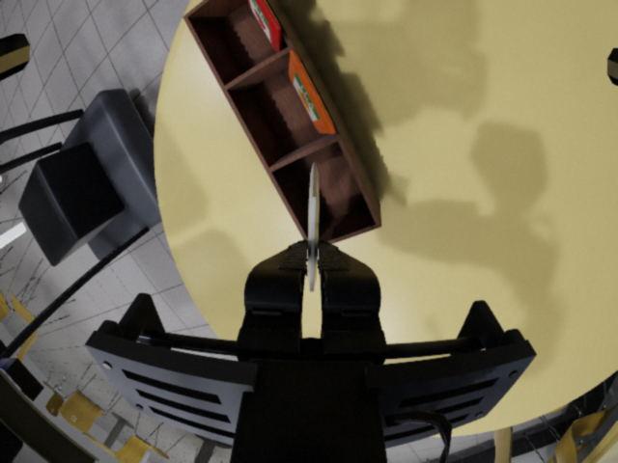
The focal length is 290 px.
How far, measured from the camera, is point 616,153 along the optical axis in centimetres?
18.6

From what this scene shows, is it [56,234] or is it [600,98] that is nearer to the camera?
[600,98]

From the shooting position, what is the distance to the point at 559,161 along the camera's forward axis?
0.703ft

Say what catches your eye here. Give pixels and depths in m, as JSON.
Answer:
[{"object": "orange sachet", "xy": [320, 113], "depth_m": 0.183}, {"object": "red sachet", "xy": [264, 13], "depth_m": 0.156}, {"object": "white sachet", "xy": [314, 244], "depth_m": 0.164}]

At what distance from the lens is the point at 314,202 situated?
152 millimetres

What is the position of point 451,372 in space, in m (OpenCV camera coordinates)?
(0.038, 0.038, 0.065)

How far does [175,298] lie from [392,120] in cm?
162.8

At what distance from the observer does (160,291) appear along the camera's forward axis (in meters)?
1.541

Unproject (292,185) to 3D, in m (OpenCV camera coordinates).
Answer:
(-0.015, -0.042, 0.263)

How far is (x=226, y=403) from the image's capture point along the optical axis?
0.225 feet

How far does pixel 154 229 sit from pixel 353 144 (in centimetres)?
134.5

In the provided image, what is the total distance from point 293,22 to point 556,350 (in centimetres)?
58.1

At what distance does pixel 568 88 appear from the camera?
0.586ft

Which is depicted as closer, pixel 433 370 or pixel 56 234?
pixel 433 370

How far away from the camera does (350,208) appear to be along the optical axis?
284 millimetres

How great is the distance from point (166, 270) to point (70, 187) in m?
0.762

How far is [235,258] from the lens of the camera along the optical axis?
1.142 feet

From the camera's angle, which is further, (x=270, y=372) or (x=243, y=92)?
(x=243, y=92)
